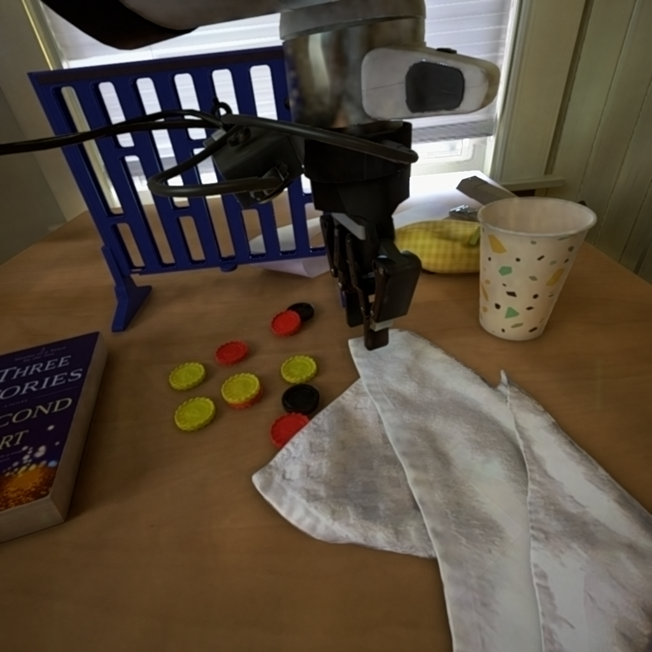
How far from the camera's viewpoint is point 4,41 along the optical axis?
709 mm

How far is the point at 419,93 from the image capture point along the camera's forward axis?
0.671ft

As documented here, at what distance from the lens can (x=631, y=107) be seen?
0.81m

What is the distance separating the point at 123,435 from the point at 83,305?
0.26 metres

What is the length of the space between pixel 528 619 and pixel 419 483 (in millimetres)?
81

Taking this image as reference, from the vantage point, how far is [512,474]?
23.9 cm

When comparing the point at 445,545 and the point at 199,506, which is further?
the point at 199,506

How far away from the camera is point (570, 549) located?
20.0 centimetres

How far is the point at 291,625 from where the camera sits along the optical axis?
7.45 inches

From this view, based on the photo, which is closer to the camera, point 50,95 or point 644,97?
point 50,95

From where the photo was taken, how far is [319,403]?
0.31 meters

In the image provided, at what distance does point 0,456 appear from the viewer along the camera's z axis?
0.850 ft

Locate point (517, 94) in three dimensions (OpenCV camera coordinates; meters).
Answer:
(0.397, -0.479, 0.779)

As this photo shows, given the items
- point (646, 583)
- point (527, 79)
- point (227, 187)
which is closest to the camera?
point (227, 187)

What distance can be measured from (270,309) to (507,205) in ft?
0.87

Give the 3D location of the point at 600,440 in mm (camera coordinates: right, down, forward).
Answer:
(189, 79, 259)

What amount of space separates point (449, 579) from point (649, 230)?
3.818 feet

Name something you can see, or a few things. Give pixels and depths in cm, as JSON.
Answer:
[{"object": "black disc", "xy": [297, 396], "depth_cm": 31.4}, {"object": "white speckled paper cup", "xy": [522, 290], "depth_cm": 31.7}, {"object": "blue upright game board", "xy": [138, 223], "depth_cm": 40.1}, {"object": "red disc", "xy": [226, 353], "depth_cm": 37.0}]
